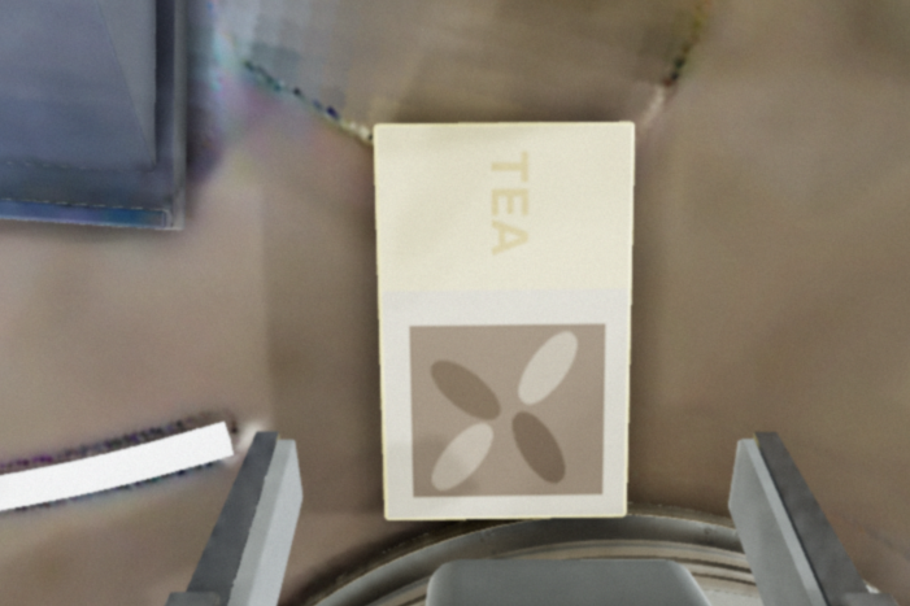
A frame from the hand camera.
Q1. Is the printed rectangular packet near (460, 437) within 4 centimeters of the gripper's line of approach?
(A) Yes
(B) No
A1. (A) Yes

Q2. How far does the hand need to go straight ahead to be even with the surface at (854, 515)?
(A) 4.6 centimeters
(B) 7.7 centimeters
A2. (A) 4.6 centimeters

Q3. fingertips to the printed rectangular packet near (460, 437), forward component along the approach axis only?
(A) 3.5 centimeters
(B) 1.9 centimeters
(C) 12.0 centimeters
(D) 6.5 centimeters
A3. (A) 3.5 centimeters

